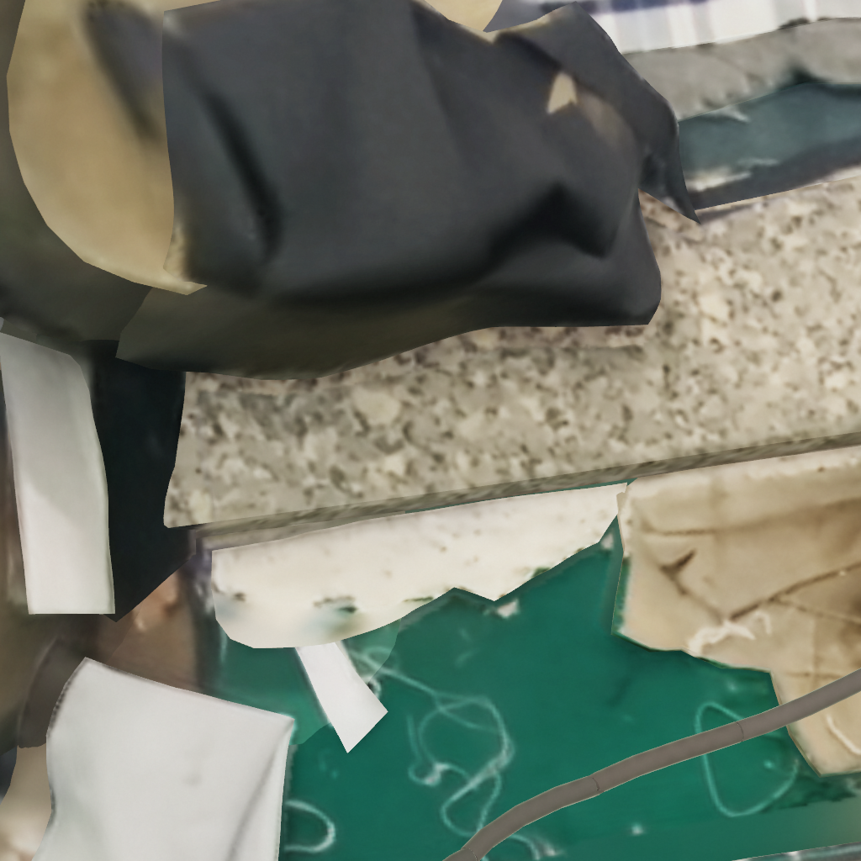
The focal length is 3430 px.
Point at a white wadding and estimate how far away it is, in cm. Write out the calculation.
Pixel: (489, 541)
Edge pixels: (214, 608), (606, 529)
Size in pixels = sqrt((606 - 214)**2 + (608 - 529)**2) = 400 px
True size ~ 16.1 cm
Distance from the camera = focal length * true size / size in pixels = 3430 * 16.1 / 400 = 138.1 cm
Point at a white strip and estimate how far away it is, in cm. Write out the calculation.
Pixel: (76, 554)
Edge pixels: (45, 346), (75, 613)
Size in pixels = sqrt((75 - 45)**2 + (613 - 346)**2) = 269 px
True size ~ 11.1 cm
Distance from the camera = focal length * true size / size in pixels = 3430 * 11.1 / 269 = 141.5 cm
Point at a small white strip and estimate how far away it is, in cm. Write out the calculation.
Pixel: (329, 685)
Edge pixels: (320, 645), (367, 732)
Size in pixels = sqrt((367 - 320)**2 + (732 - 645)**2) = 99 px
True size ~ 4.0 cm
Distance from the camera = focal length * true size / size in pixels = 3430 * 4.0 / 99 = 138.6 cm
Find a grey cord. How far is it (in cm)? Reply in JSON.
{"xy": [569, 789], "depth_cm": 104.6}
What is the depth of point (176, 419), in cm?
137.3
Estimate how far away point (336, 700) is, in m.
1.362
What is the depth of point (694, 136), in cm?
141.9
